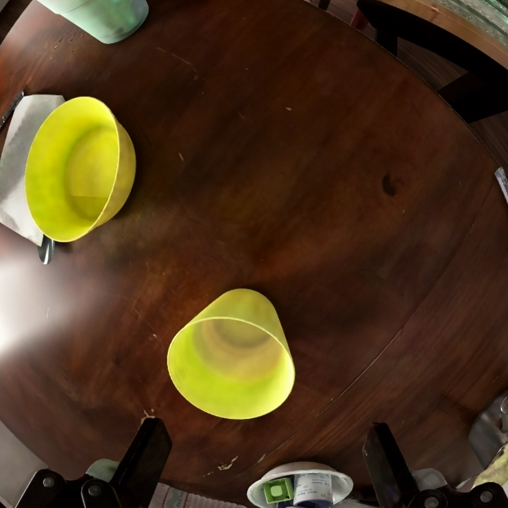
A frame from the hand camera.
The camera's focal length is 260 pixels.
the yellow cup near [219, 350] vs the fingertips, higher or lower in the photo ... higher
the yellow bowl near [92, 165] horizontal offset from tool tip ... left by 17.1 cm
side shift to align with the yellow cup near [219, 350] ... left by 4.4 cm
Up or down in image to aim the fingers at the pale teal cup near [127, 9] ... up
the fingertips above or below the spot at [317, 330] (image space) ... below
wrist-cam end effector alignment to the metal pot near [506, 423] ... right by 24.3 cm and down by 11.1 cm
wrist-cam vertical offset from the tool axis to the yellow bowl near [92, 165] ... up by 13.9 cm
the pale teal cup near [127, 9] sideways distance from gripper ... left by 13.7 cm
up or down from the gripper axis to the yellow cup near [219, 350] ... down
